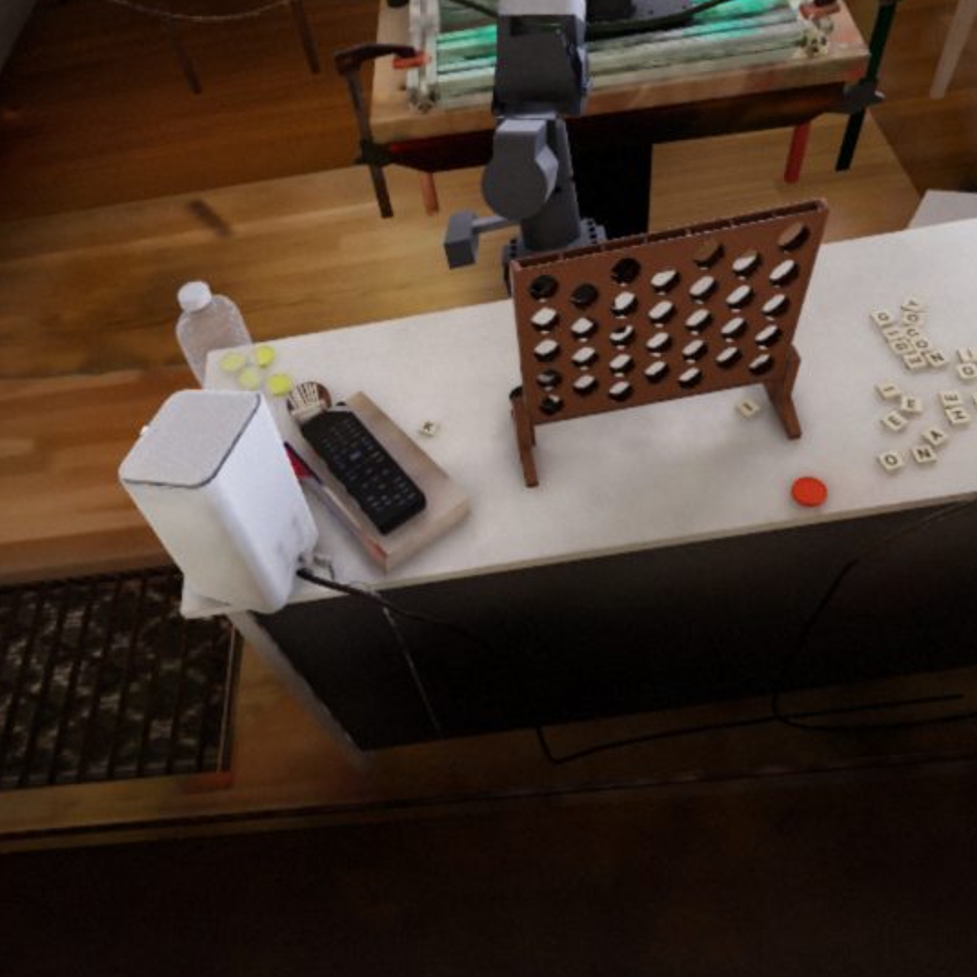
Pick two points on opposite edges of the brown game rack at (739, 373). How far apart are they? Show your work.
Real span ≈ 25.3 cm
Edge pixels: (520, 371), (798, 320)
Span in the image = √((798 - 520)² + (371 - 320)²) = 283 px
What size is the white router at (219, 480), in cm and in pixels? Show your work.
Real span ≈ 20.6 cm
Edge pixels: (165, 401), (292, 586)
Span in the image = √((292 - 165)² + (586 - 401)²) = 224 px
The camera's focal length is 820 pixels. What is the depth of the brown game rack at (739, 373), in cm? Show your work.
Distance = focal length · real span / span in the image = 820 · 25.3 / 283 = 73.3 cm
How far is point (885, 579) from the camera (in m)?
0.903
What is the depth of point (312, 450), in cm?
85.8
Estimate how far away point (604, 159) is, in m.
1.105
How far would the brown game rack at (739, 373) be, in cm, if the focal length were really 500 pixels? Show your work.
Distance = focal length · real span / span in the image = 500 · 25.3 / 283 = 44.7 cm
